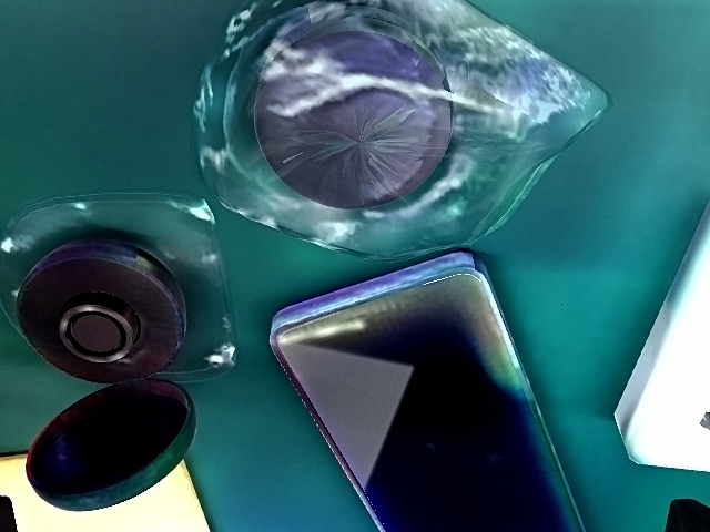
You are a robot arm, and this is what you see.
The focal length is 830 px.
The estimated depth of the dark round disc at (150,426) from the camera is 0.28 metres.
Of point (563,185) and the dark phone at (446,433), the shallower in depth is point (563,185).
Measured from the camera, the closer of point (628,298) and point (549,1) is point (549,1).
